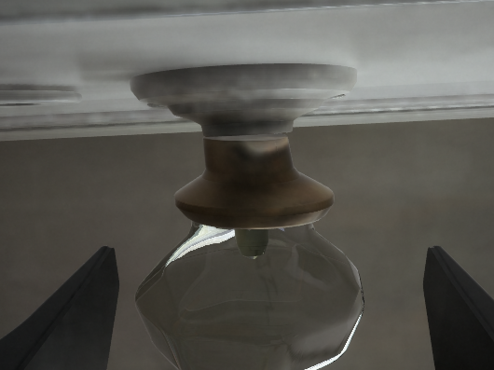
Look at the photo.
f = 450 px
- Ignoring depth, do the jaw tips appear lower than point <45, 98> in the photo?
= yes
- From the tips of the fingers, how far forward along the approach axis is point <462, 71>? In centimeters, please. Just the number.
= 2.5
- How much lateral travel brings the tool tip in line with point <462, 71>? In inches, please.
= right 2.0
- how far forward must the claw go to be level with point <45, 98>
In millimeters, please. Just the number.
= 7
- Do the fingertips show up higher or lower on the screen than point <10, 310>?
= higher
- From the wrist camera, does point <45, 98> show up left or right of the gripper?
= left
